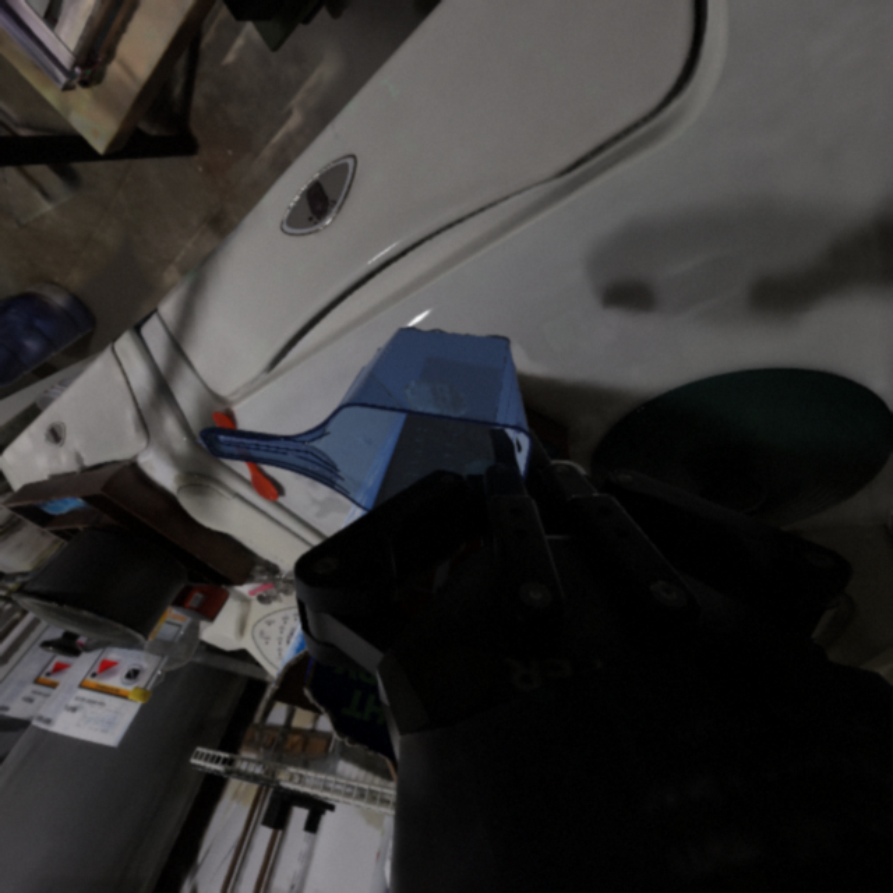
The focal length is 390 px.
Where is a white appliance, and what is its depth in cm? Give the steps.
Location: (473, 131)
Edges: (374, 75), (467, 214)
Size in pixels = sqrt((467 - 374)^2 + (214 - 75)^2) = 167 px
True size ≈ 12.3 cm
Distance = focal length * true size / size in pixels = 390 * 12.3 / 167 = 28.7 cm
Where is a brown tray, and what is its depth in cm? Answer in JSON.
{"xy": [119, 484], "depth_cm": 57.3}
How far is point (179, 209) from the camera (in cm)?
121.4
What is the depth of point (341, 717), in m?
0.178
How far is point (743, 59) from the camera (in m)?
0.204
